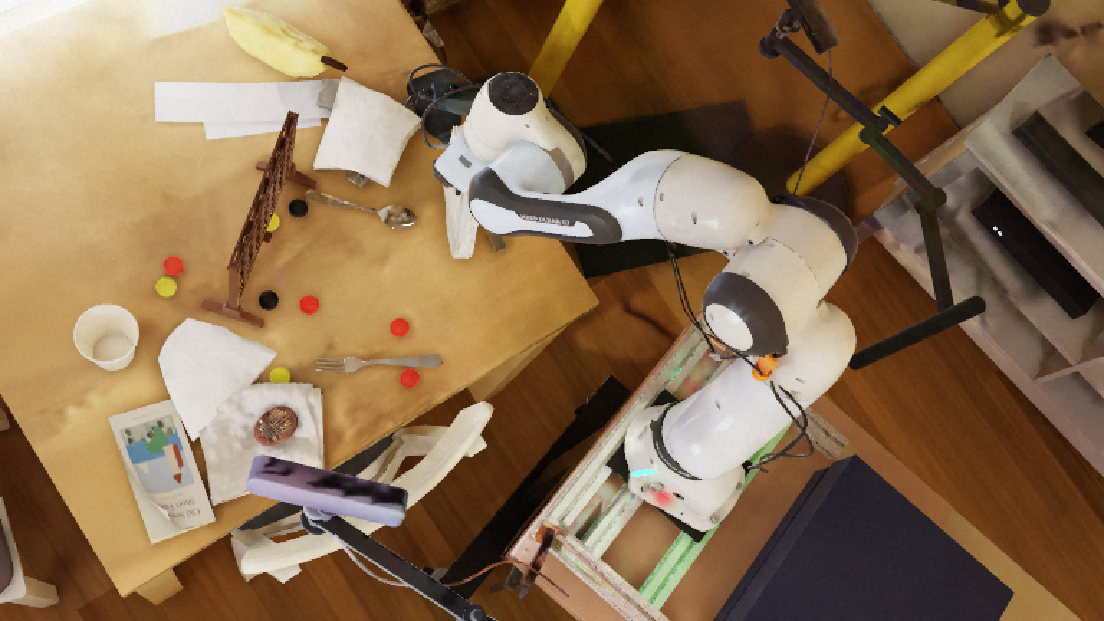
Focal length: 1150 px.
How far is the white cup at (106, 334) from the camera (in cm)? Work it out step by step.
Real size ≈ 9.0 cm
Edges: (93, 361), (121, 307)
Size in the image = sqrt((121 - 93)^2 + (361 - 307)^2) = 61 px
Distance = focal length * real size / size in the image = 1150 * 9.0 / 61 = 169.7 cm
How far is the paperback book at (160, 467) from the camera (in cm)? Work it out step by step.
Real size ≈ 20.0 cm
Edges: (141, 408), (183, 533)
Size in the image = sqrt((183 - 141)^2 + (533 - 408)^2) = 132 px
Distance = focal length * real size / size in the image = 1150 * 20.0 / 132 = 174.2 cm
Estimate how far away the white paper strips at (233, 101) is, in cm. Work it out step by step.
Real size ≈ 26.2 cm
Edges: (155, 102), (316, 100)
Size in the image = sqrt((316 - 155)^2 + (102 - 100)^2) = 161 px
Distance = focal length * real size / size in the image = 1150 * 26.2 / 161 = 187.1 cm
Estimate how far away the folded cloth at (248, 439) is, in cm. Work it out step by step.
Real size ≈ 18.9 cm
Edges: (204, 454), (323, 415)
Size in the image = sqrt((323 - 204)^2 + (454 - 415)^2) = 125 px
Distance = focal length * real size / size in the image = 1150 * 18.9 / 125 = 173.9 cm
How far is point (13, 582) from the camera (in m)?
1.923
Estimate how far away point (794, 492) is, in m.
2.035
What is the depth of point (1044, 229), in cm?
253.4
